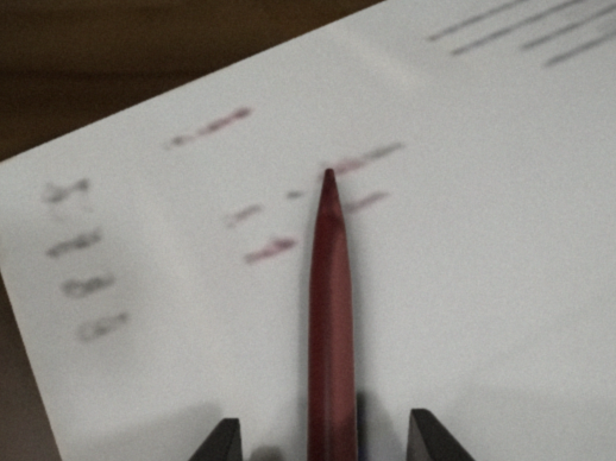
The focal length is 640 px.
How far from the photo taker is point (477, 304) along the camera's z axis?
0.444ft

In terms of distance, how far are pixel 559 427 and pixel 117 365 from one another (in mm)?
88

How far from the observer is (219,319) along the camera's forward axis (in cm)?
13.5

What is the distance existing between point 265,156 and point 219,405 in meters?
0.061

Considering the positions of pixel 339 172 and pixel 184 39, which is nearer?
pixel 339 172

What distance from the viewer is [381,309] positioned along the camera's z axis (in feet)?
0.444

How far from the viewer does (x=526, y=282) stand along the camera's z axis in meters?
0.138

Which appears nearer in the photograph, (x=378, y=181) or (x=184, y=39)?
(x=378, y=181)

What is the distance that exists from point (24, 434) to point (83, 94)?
8.9 cm

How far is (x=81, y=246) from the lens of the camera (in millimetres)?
145

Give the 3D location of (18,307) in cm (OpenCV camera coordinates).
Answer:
(-6.3, 1.7, 13.8)

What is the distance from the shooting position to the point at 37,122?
0.543 feet

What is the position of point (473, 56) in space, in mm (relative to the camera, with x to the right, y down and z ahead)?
(44, -46, 171)

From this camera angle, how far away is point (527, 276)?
0.138 meters

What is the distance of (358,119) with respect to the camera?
161 mm

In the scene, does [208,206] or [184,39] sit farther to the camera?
[184,39]
